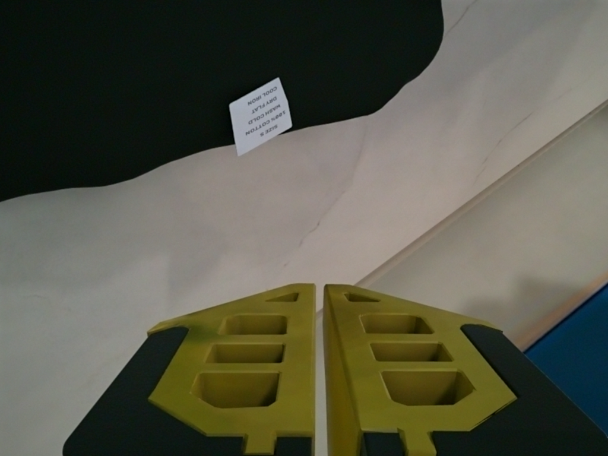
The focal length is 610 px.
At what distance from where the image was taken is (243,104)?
0.253 meters

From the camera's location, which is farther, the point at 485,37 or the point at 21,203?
the point at 485,37

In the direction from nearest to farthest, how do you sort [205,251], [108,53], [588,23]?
[108,53], [205,251], [588,23]

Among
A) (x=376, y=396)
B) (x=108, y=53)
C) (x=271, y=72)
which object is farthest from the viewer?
(x=271, y=72)

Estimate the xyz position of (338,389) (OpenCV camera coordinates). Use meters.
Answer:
(0.005, 0.024, 0.089)

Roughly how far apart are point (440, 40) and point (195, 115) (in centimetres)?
13.4

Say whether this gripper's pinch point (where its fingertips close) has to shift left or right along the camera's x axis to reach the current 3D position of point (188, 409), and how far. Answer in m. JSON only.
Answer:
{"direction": "left", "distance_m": 0.017}

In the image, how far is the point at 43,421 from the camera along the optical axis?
0.393 metres

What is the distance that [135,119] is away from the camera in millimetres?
239

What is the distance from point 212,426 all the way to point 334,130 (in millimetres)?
314

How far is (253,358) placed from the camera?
91 mm

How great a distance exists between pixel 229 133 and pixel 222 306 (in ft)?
0.567

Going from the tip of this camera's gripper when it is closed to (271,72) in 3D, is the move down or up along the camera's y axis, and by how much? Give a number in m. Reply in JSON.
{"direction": "up", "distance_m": 0.081}

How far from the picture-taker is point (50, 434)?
40.8 cm

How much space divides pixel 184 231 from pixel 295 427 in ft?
0.957

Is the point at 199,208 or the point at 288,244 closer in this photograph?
the point at 199,208

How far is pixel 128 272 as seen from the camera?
34.4cm

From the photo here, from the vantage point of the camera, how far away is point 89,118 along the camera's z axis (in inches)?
8.96

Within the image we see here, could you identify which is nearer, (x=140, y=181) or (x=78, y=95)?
(x=78, y=95)

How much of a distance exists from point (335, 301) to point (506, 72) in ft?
1.256

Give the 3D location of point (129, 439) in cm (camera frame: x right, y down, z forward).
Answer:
(-1.8, 2.2, 6.3)

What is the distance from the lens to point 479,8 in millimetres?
372

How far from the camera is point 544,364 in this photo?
497 mm

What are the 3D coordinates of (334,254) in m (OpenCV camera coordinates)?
(0.024, 0.021, 0.474)

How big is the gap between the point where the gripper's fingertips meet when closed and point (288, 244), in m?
0.294

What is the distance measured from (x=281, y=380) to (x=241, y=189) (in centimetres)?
28.2

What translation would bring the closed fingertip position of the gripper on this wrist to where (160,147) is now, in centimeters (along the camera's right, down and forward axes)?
(-6.4, -4.8, 12.4)
